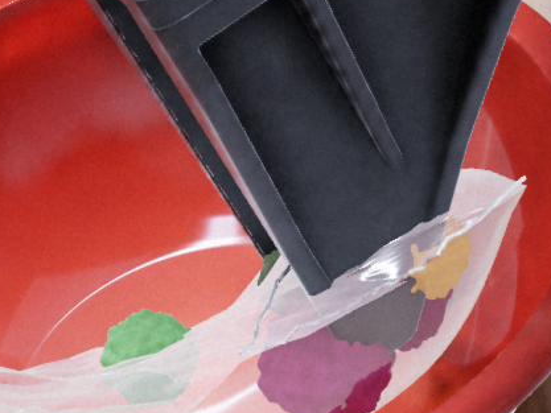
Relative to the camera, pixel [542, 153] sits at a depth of fifty-one centimetres.
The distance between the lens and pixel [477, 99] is forty-four centimetres.
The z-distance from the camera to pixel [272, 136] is forty-three centimetres.
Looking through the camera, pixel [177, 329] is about forty-six centimetres away.
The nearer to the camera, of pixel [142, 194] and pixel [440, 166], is pixel [440, 166].
